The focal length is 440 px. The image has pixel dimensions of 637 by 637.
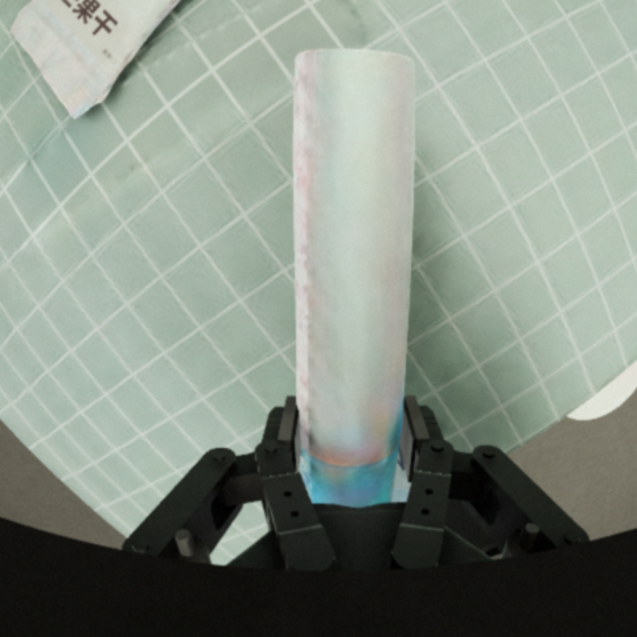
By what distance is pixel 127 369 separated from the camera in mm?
328

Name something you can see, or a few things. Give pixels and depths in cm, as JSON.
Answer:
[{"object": "white snack bag", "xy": [94, 3], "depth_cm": 20.8}]

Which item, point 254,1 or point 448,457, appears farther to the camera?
point 254,1

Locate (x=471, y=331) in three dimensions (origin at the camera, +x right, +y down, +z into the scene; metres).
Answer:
(0.111, 0.010, 0.303)

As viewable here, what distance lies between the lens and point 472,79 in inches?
9.46

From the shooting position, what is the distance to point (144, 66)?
24.4 centimetres

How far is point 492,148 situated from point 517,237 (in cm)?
6.4

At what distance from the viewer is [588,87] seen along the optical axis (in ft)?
0.767

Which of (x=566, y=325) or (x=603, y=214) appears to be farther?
(x=566, y=325)

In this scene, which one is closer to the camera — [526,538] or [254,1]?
[526,538]

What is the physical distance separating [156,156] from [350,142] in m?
0.190

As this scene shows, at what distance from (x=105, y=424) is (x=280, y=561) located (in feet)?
1.001

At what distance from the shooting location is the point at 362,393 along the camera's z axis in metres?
0.160

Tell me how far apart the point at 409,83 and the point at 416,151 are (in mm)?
137

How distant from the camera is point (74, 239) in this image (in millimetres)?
291

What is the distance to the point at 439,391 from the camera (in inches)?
12.69

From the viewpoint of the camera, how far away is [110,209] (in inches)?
11.09

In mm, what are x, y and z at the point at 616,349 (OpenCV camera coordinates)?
(248, 30, 305)
